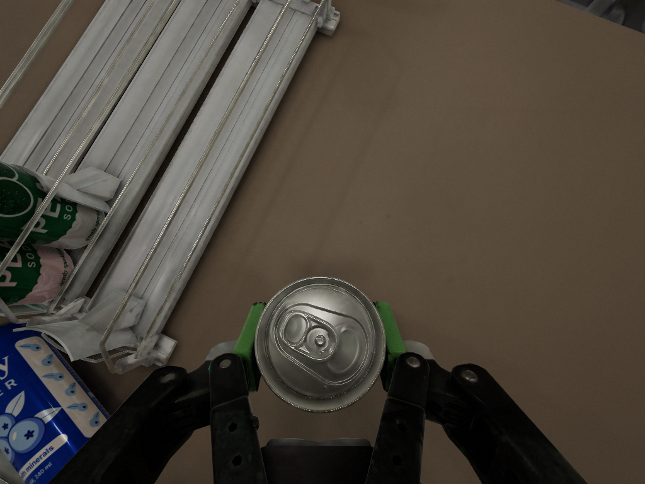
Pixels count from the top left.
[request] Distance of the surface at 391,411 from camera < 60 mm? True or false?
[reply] False.
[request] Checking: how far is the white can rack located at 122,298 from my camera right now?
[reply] 227 mm.
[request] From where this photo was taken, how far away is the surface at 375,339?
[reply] 112 mm.
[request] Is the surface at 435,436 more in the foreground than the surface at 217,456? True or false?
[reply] False.
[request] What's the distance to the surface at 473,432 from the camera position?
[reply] 100 mm.
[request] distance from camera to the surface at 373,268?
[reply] 251 mm.
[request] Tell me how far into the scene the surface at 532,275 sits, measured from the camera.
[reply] 250 mm.
